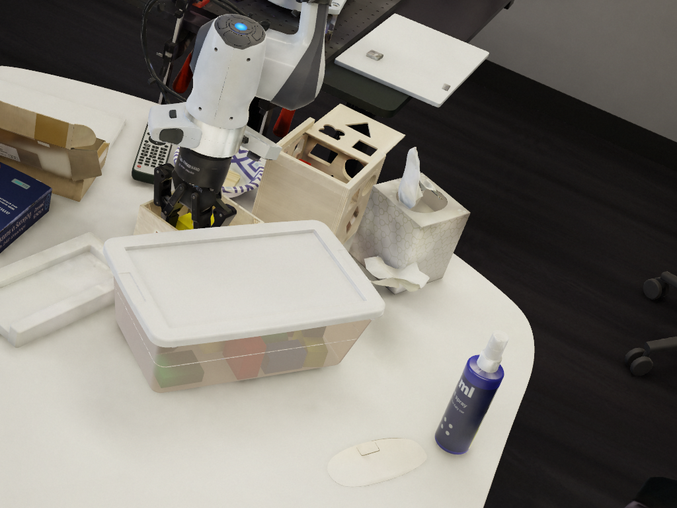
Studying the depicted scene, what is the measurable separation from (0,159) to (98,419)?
1.680 ft

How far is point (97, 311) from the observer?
1583 mm

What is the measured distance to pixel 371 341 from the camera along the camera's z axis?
169.1 cm

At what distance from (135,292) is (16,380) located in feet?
0.594

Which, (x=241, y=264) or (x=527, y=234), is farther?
(x=527, y=234)

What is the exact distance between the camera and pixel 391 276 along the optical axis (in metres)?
1.687

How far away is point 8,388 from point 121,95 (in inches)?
29.89

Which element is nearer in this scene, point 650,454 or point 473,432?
point 473,432

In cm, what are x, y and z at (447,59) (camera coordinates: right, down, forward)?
(20.1, -35.8, 215.7)

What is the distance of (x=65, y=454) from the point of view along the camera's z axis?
1.371m

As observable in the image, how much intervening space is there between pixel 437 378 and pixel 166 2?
2.802 ft

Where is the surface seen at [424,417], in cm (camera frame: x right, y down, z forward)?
(11.6, 22.2, 159.2)

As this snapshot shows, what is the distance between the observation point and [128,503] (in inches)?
52.69

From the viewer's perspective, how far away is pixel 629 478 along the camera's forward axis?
108.74 inches

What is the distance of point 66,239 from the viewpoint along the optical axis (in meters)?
1.688

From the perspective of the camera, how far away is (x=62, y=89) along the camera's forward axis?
201.0 cm

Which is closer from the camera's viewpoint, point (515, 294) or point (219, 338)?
point (219, 338)
